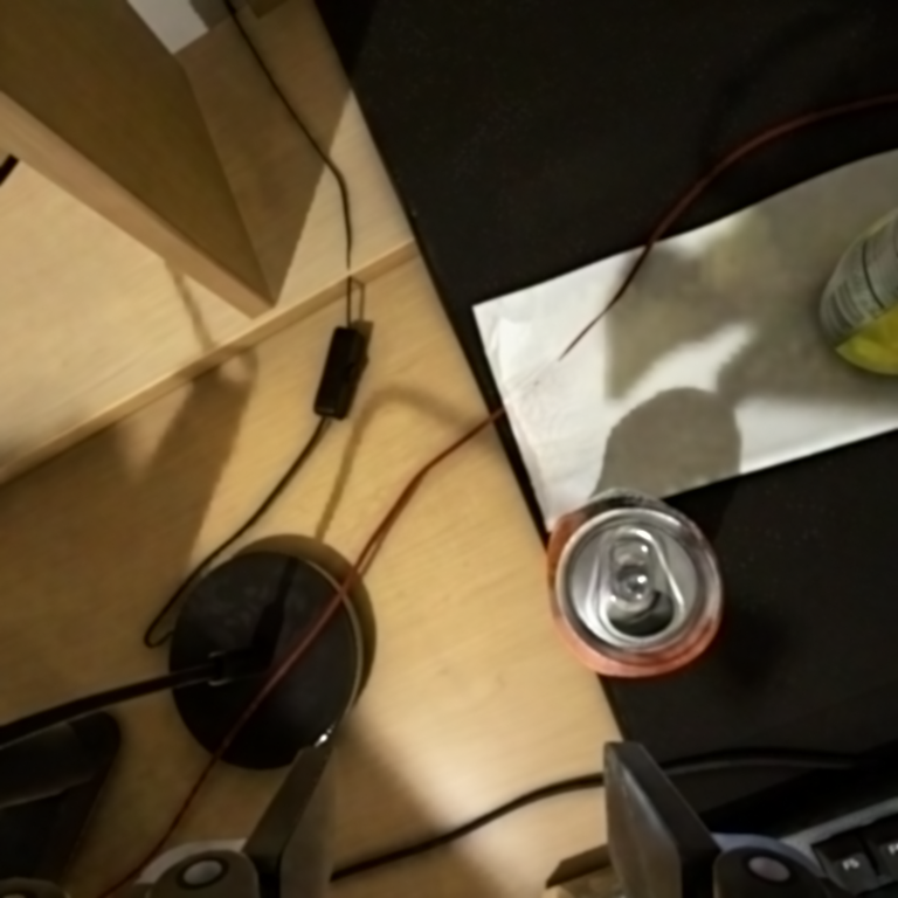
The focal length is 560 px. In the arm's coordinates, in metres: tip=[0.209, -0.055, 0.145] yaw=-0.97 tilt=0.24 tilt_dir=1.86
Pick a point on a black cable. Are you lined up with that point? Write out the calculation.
Black cable: pixel (425, 847)
Going straight down, the gripper lands at: (542, 634)
Error right in the picture ≈ -0.065 m
Error up in the picture ≈ -0.112 m
Picture right, in the arm's axes = (cos(yaw), sin(yaw)) = (cos(-0.97), sin(-0.97)) = (0.565, -0.825)
Picture up, in the arm's axes = (-sin(yaw), cos(yaw)) = (0.825, 0.565)
Move = error right × picture right + error up × picture up = -0.065 × (0.565, -0.825) + (-0.112) × (0.825, 0.565) = (-0.129, -0.010) m
Goal = tip + move = (0.209, -0.055) + (-0.129, -0.010) = (0.080, -0.065) m
Distance to move = √((-0.129)² + (-0.010)²) = 0.129 m
Lined up (within 0.02 m)? 0.129 ≥ 0.02, so no
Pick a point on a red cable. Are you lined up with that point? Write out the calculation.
Red cable: pixel (181, 813)
Going straight down, the gripper lands at: (542, 634)
Error right in the picture ≈ -0.206 m
Error up in the picture ≈ -0.104 m
Picture right, in the arm's axes = (cos(yaw), sin(yaw)) = (cos(-0.97), sin(-0.97)) = (0.565, -0.825)
Picture up, in the arm's axes = (-sin(yaw), cos(yaw)) = (0.825, 0.565)
Move = error right × picture right + error up × picture up = -0.206 × (0.565, -0.825) + (-0.104) × (0.825, 0.565) = (-0.202, 0.111) m
Goal = tip + move = (0.209, -0.055) + (-0.202, 0.111) = (0.007, 0.056) m
Distance to move = √((-0.202)² + 0.111²) = 0.230 m
Lined up (within 0.02 m)? 0.230 ≥ 0.02, so no
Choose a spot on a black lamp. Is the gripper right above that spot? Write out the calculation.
Black lamp: pixel (274, 592)
Going straight down, the gripper lands at: (542, 634)
Error right in the picture ≈ -0.156 m
Error up in the picture ≈ 0.021 m
Picture right, in the arm's axes = (cos(yaw), sin(yaw)) = (cos(-0.97), sin(-0.97)) = (0.565, -0.825)
Picture up, in the arm's axes = (-sin(yaw), cos(yaw)) = (0.825, 0.565)
Move = error right × picture right + error up × picture up = -0.156 × (0.565, -0.825) + 0.021 × (0.825, 0.565) = (-0.071, 0.141) m
Goal = tip + move = (0.209, -0.055) + (-0.071, 0.141) = (0.138, 0.086) m
Distance to move = √((-0.071)² + 0.141²) = 0.158 m
Lined up (within 0.02 m)? 0.158 ≥ 0.02, so no
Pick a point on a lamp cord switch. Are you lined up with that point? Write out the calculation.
Lamp cord switch: pixel (332, 408)
Going straight down, the gripper lands at: (542, 634)
Error right in the picture ≈ -0.122 m
Error up in the picture ≈ 0.131 m
Picture right, in the arm's axes = (cos(yaw), sin(yaw)) = (cos(-0.97), sin(-0.97)) = (0.565, -0.825)
Picture up, in the arm's axes = (-sin(yaw), cos(yaw)) = (0.825, 0.565)
Move = error right × picture right + error up × picture up = -0.122 × (0.565, -0.825) + 0.131 × (0.825, 0.565) = (0.039, 0.175) m
Goal = tip + move = (0.209, -0.055) + (0.039, 0.175) = (0.248, 0.120) m
Distance to move = √(0.039² + 0.175²) = 0.179 m
Lined up (within 0.02 m)? 0.179 ≥ 0.02, so no
